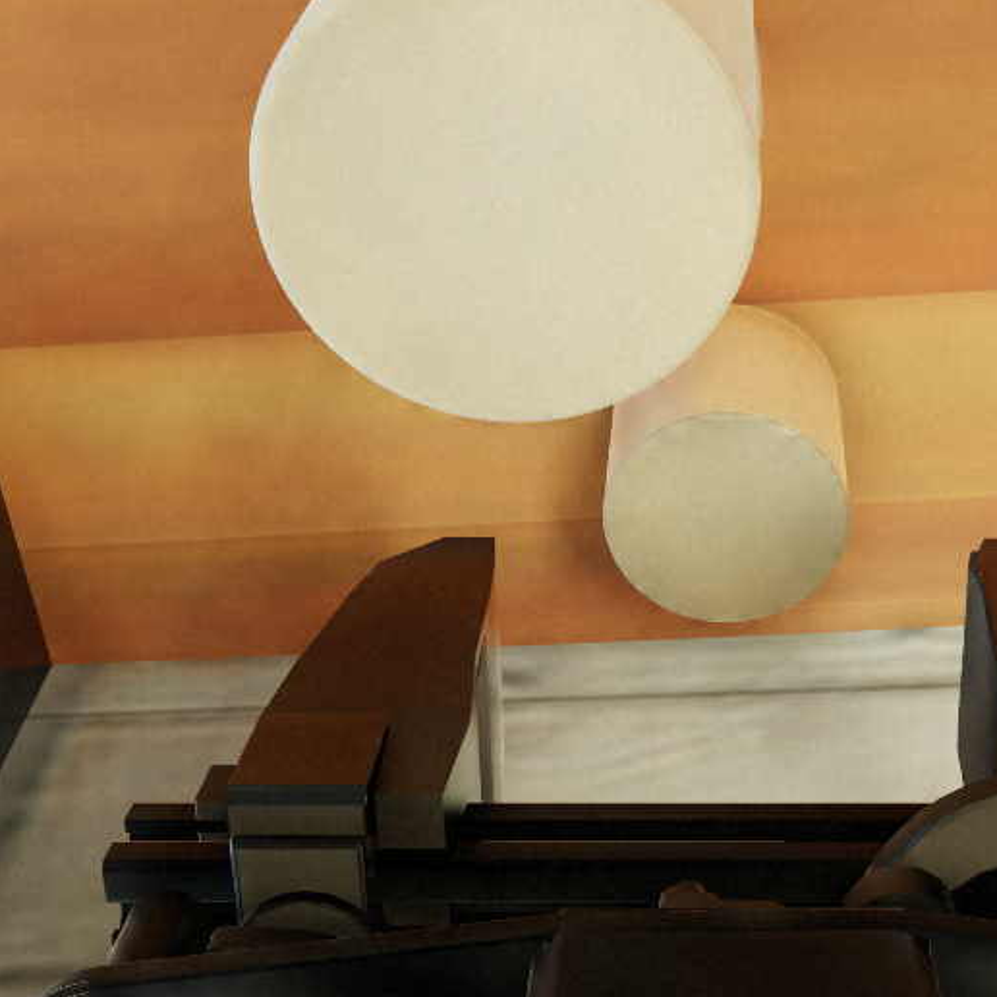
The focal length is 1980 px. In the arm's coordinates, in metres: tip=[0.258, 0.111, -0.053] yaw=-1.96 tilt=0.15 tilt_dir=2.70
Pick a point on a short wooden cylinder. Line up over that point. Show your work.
Short wooden cylinder: at (748, 451)
Spot straight below the gripper: (728, 515)
Gap right in the image: about 0.003 m
Gap up in the image: about 0.009 m
Image right, in the arm's axes = (cos(yaw), sin(yaw)) = (cos(-1.96), sin(-1.96)) = (-0.379, -0.925)
Image up, in the arm's axes = (-sin(yaw), cos(yaw)) = (0.925, -0.379)
Move = gap right * image right + gap up * image up = 0.003 * (-0.379, -0.925) + 0.009 * (0.925, -0.379) = (0.007, -0.006) m
Target = tip + move = (0.258, 0.111) + (0.007, -0.006) = (0.265, 0.105) m
Length of the move = sqrt(0.007^2 + (-0.006)^2) = 0.009 m
Lined up already (within 0.02 m)? 0.009 < 0.02, so yes
